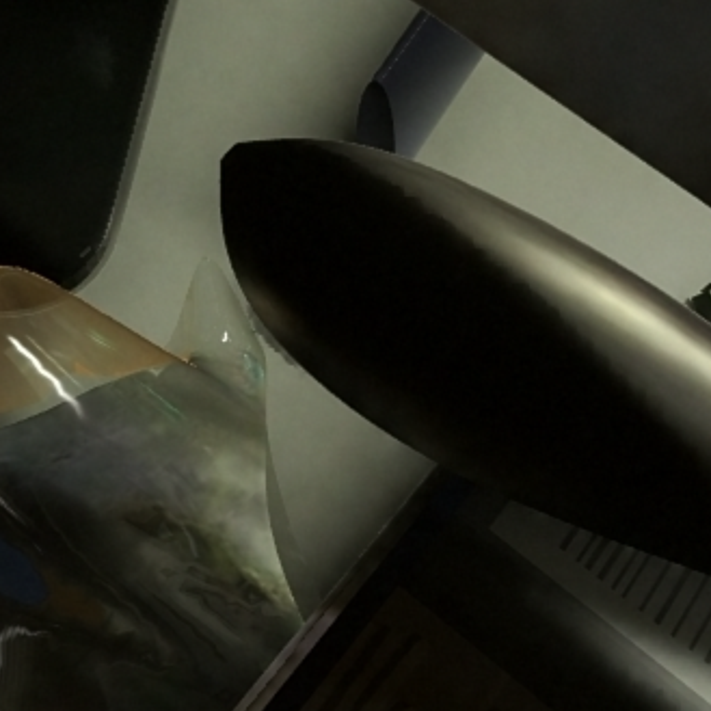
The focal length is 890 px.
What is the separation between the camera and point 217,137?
14.8 centimetres

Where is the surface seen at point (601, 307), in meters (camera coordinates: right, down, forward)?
(0.021, -0.004, 0.074)

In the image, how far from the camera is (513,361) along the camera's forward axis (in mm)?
73

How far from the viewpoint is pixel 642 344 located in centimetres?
7.4

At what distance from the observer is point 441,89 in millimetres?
132

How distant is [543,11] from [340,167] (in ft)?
0.098

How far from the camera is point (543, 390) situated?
0.238ft

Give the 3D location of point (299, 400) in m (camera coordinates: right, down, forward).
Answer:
(-0.008, 0.006, 0.129)

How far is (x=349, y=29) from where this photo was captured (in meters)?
0.161

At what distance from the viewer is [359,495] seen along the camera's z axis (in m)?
0.123

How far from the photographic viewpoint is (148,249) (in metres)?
0.137

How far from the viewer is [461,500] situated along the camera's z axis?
8.6 centimetres

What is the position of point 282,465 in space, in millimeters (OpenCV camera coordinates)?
(-10, 15, 124)
